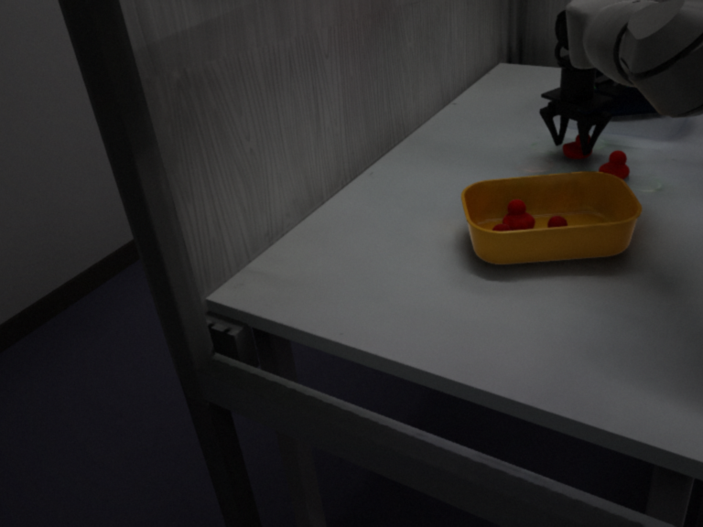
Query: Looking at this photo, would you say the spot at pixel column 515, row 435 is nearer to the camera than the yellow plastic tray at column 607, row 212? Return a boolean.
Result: False
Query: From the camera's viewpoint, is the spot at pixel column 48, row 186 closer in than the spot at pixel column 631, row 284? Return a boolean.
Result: False
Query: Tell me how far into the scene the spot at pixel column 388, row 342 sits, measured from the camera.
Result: 2.9 feet.
